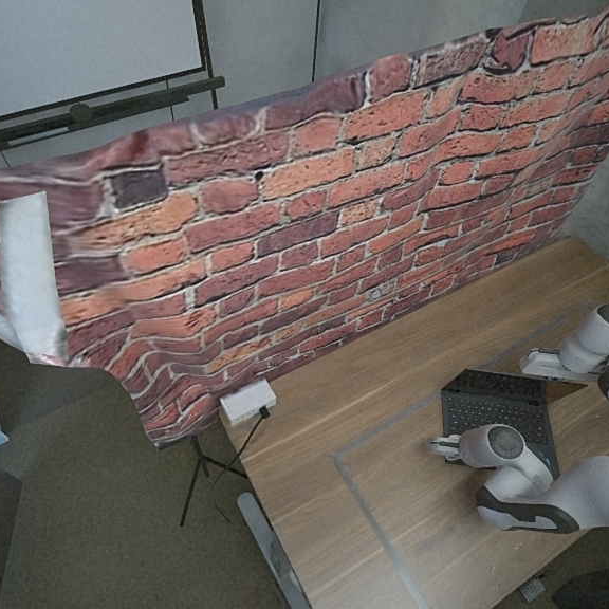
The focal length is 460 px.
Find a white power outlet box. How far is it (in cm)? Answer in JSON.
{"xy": [242, 409], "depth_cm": 125.2}
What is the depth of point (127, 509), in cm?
194.3
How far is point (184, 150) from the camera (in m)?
0.665
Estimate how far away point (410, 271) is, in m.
1.341
